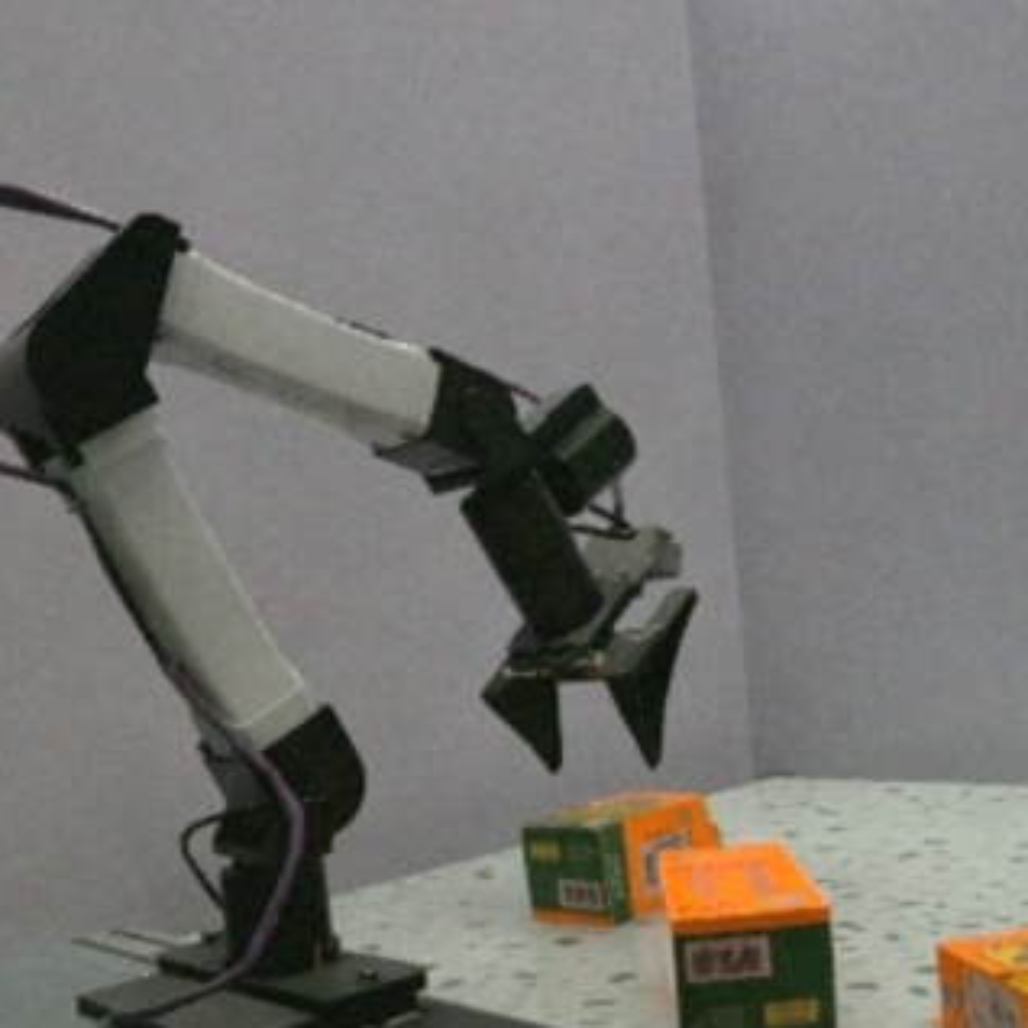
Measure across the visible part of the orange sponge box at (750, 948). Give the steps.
True span ≈ 7.6 cm
Edge pixels: (666, 956), (833, 941)
Apparent span = √((833 - 666)² + (956 - 941)²) = 168 px
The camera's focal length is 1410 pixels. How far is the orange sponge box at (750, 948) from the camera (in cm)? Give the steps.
Depth = focal length · true span / apparent span = 1410 · 7.6 / 168 = 63.8 cm
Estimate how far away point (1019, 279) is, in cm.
126.5
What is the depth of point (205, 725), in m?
0.815
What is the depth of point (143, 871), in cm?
110.1
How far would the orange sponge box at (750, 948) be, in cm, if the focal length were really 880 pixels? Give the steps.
Depth = focal length · true span / apparent span = 880 · 7.6 / 168 = 39.8 cm
